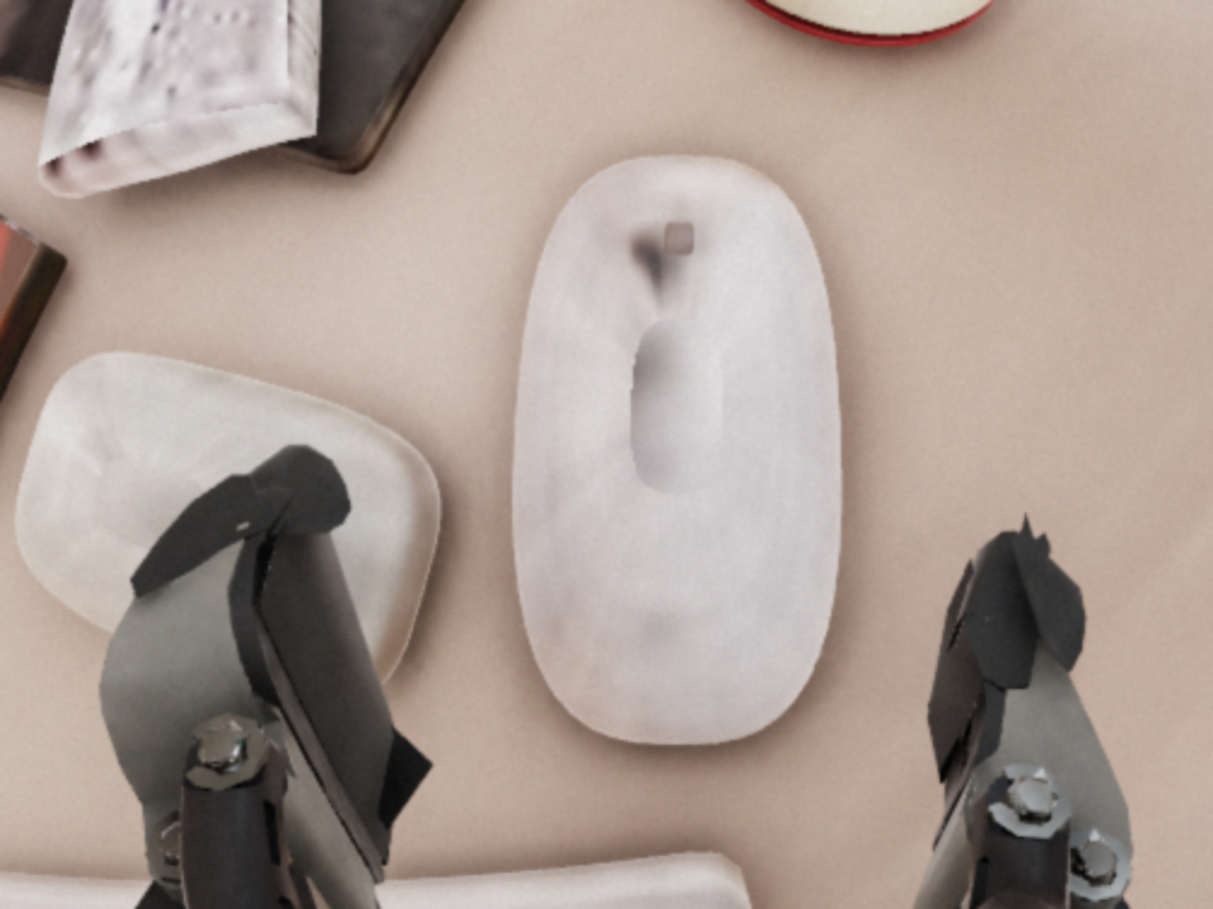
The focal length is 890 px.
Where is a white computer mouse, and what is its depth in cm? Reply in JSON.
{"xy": [718, 615], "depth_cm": 16.4}
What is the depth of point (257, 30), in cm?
17.9
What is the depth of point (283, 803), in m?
0.074
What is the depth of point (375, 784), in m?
0.114
